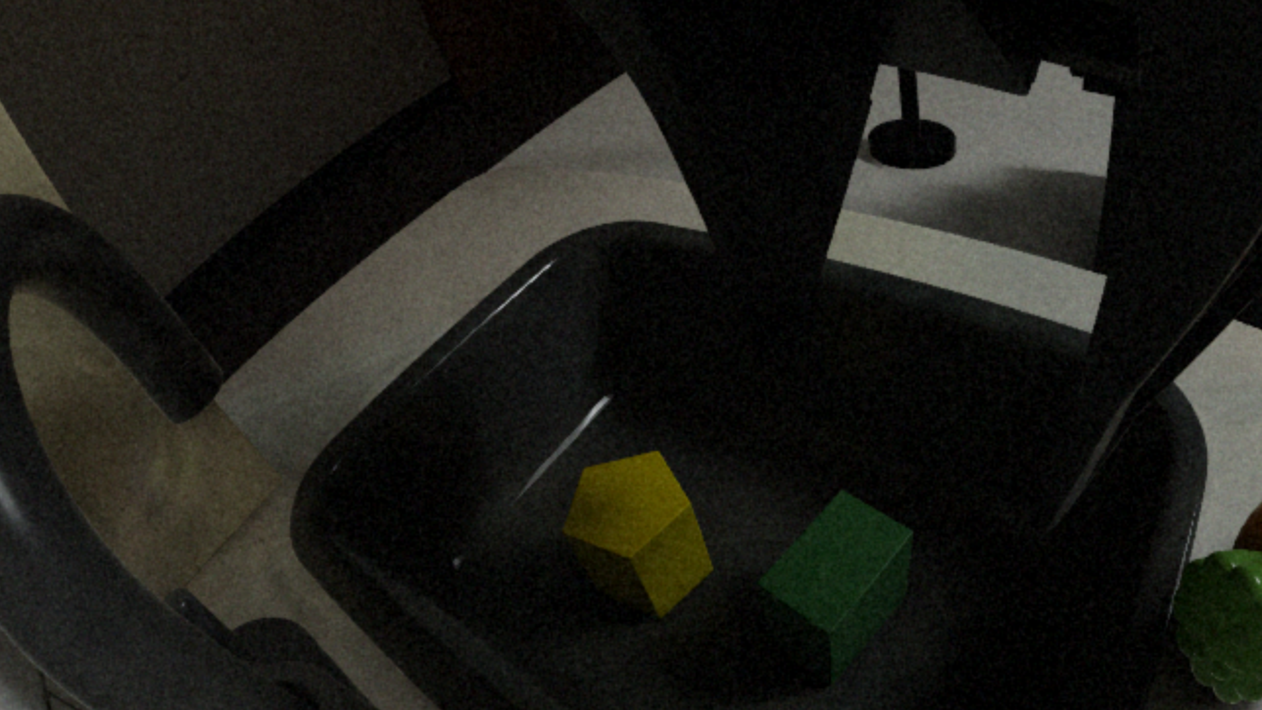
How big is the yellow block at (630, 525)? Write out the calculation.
True span ≈ 5.3 cm
Edges: (593, 465), (679, 602)
Apparent span = √((679 - 593)² + (602 - 465)²) = 162 px
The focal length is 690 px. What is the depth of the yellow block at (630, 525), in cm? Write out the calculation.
Depth = focal length × true span / apparent span = 690 × 5.3 / 162 = 22.6 cm
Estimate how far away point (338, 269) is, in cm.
166.9
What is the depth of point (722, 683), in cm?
20.5
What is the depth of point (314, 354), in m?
0.283
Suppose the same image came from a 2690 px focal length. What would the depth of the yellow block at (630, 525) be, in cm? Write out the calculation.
Depth = focal length × true span / apparent span = 2690 × 5.3 / 162 = 88.0 cm
